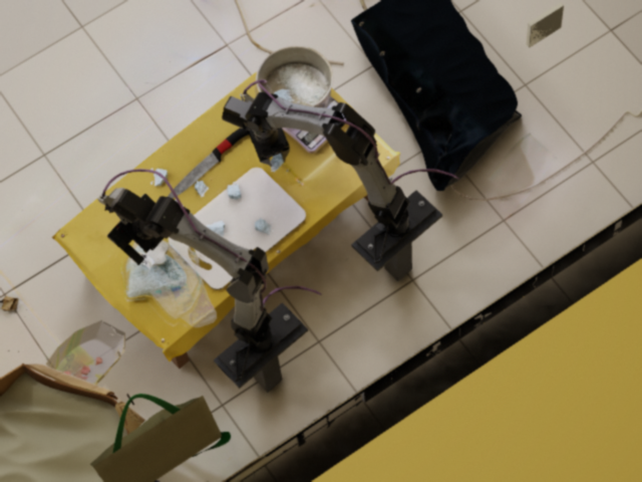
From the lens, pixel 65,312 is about 15.4 ft away.
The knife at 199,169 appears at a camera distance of 15.1 ft.
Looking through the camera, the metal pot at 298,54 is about 15.2 ft away.
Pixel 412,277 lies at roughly 15.4 ft from the camera.
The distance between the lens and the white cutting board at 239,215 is 14.8 ft.
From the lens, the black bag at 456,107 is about 15.6 ft away.
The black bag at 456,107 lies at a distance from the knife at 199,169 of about 2.4 ft.
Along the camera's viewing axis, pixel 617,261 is 15.3 ft out.
